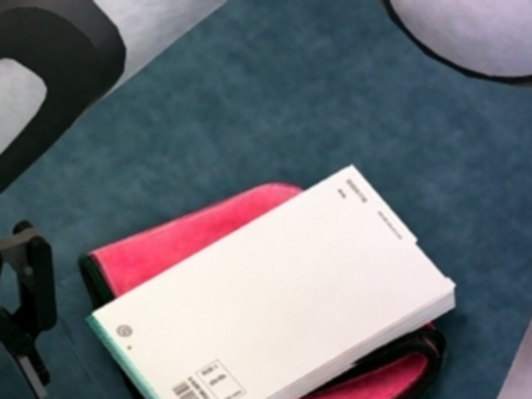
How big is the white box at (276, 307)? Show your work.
Actual size ~ 19.8 cm
Edges: (138, 389), (408, 230)
Size in the image = sqrt((408 - 138)**2 + (389 - 230)**2) = 313 px
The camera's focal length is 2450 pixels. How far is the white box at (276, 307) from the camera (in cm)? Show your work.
Distance from the camera = focal length * actual size / size in the image = 2450 * 19.8 / 313 = 155.0 cm
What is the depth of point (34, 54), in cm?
95.6
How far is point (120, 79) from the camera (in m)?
0.97
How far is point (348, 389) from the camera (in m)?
1.49
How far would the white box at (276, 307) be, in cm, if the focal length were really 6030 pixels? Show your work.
Distance from the camera = focal length * actual size / size in the image = 6030 * 19.8 / 313 = 381.5 cm
